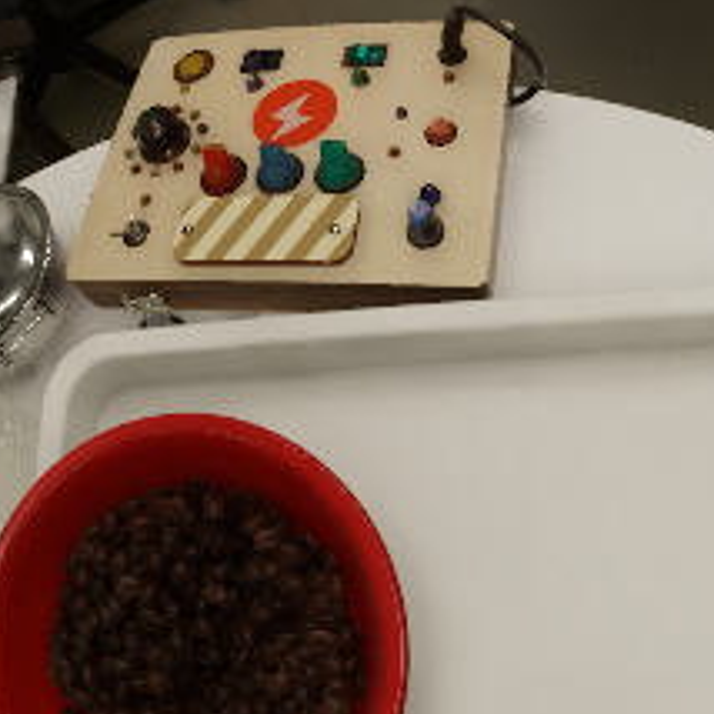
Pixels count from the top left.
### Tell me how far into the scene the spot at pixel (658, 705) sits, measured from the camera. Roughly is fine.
Looks like 10 in.

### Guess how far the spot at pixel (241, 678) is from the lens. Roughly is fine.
About 11 in.

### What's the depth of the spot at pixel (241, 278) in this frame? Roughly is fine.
14 in from the camera.

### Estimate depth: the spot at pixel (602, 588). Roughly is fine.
Maybe 11 in.

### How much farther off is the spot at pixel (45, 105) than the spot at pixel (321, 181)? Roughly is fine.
Looks like 48 in.

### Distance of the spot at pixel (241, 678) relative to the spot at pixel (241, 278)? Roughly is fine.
Just about 6 in.

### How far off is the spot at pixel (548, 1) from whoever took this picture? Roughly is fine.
55 in.

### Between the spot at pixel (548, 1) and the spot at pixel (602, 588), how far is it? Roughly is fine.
Just about 53 in.

